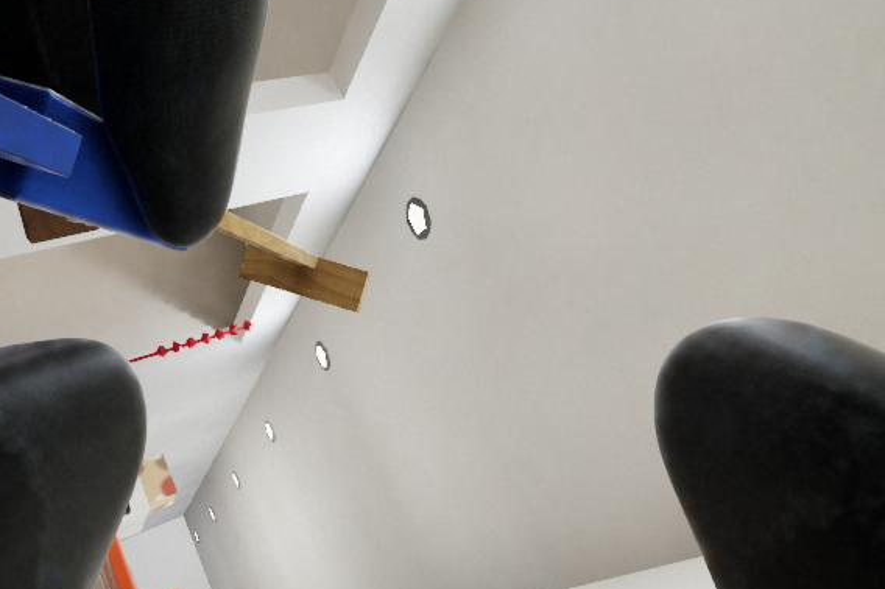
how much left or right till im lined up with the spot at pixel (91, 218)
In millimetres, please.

Maybe 47 millimeters left.

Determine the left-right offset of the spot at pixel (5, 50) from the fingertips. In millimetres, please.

58 millimeters left, approximately.

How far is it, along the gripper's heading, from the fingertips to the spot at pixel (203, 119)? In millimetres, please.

About 53 millimeters along the axis.

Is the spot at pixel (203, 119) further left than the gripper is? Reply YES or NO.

YES.

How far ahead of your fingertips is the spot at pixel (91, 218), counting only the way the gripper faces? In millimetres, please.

52 millimeters ahead.

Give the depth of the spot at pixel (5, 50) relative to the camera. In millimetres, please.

113 millimeters or so.

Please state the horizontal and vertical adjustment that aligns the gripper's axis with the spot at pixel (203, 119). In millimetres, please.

Move 29 millimeters left and 17 millimeters up.

